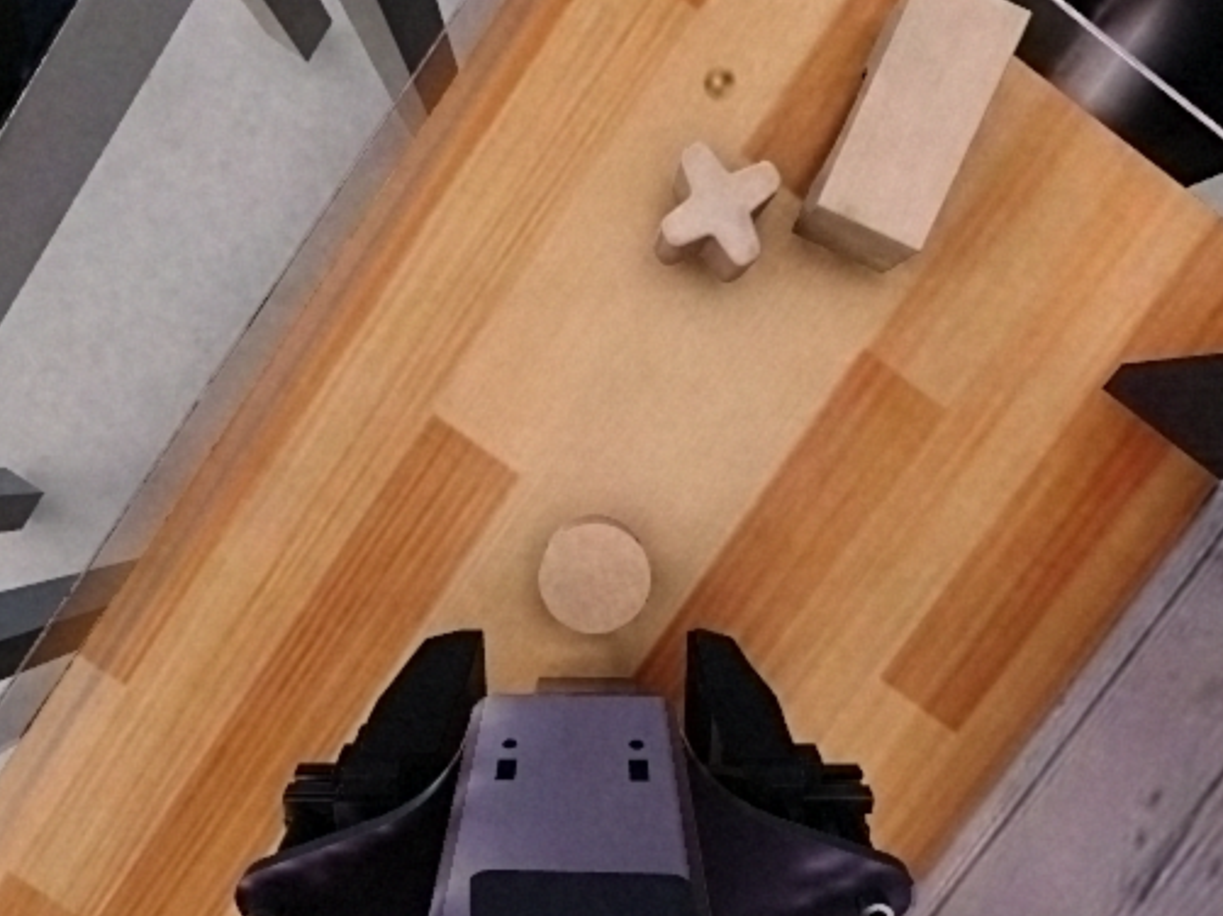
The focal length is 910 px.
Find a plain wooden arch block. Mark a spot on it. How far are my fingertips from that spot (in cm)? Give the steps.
Where the fingertips would meet: at (577, 683), depth ≈ 19.8 cm
Plain wooden arch block: at (931, 47), depth ≈ 21.5 cm
Forward = object depth − fingertip depth = 21.5 − 19.8 = 1.7 cm
Right of the fingertips ≈ 8.4 cm
Down from the fingertips ≈ -14.8 cm
Straight-line distance = √(forward² + right² + down²) = √(1.7² + 8.4² + (-14.8)²) = 17.1 cm
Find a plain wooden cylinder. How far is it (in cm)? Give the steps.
Position in the image: (595, 571)
Edge pixels: (594, 514), (594, 632)
Size in pixels = 632 − 514 = 118 px
True size ≈ 3.1 cm
Depth = focal length × true size ÷ size in pixels = 910 × 3.1 ÷ 118 = 23.9 cm
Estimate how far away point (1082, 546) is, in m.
0.257
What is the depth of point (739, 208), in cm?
22.3
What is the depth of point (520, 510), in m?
0.256
